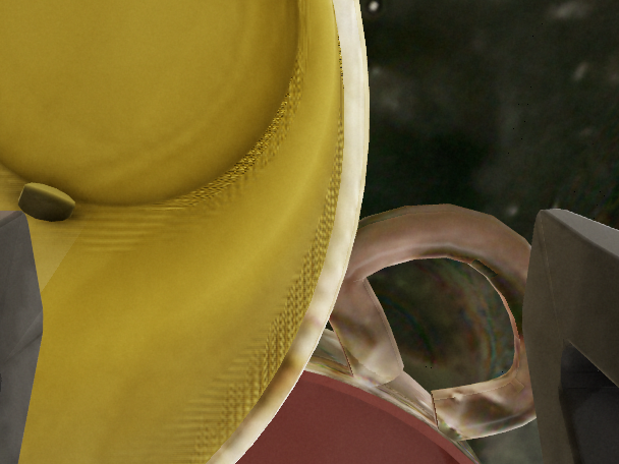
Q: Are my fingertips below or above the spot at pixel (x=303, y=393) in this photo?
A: Above
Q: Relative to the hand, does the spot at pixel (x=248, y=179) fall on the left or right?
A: Left
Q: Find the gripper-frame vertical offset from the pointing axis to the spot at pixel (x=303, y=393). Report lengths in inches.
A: 7.4 in down
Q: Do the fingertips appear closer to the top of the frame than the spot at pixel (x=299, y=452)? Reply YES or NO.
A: YES
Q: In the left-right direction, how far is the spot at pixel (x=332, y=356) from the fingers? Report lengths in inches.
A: 0.4 in right
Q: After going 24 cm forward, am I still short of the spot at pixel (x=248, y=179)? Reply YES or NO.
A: NO
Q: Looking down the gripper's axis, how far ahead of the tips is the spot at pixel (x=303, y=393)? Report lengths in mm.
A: 191 mm
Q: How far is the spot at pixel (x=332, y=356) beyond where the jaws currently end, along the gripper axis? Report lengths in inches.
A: 6.1 in
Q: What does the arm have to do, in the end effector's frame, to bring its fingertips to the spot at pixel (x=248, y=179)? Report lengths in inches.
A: 0.5 in left, 3.0 in down, 6.0 in forward
